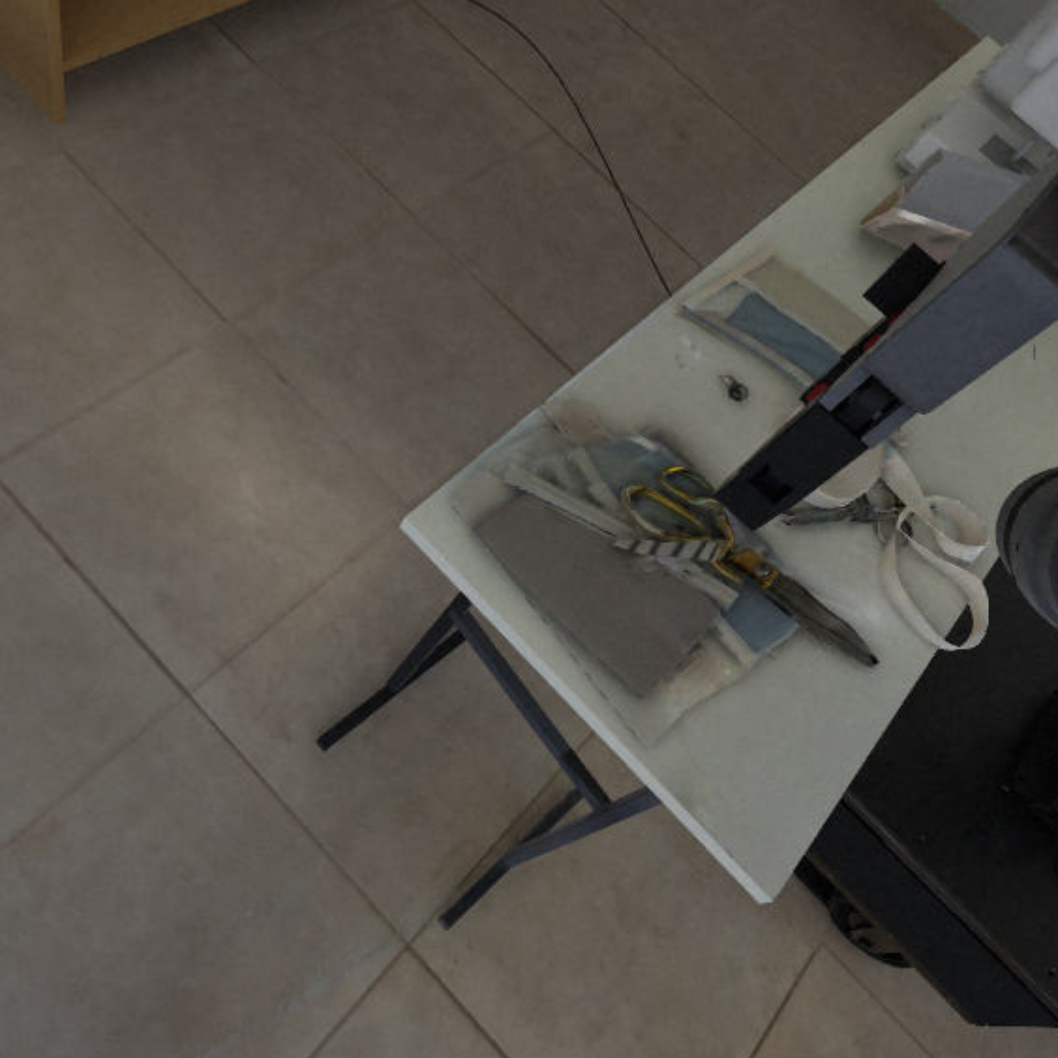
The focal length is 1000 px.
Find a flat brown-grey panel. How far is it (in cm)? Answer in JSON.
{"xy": [550, 559], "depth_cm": 79.3}
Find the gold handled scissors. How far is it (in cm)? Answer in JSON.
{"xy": [788, 604], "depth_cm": 83.9}
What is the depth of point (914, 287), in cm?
58.8
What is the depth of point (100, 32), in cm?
177.2
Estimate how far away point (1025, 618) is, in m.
1.39
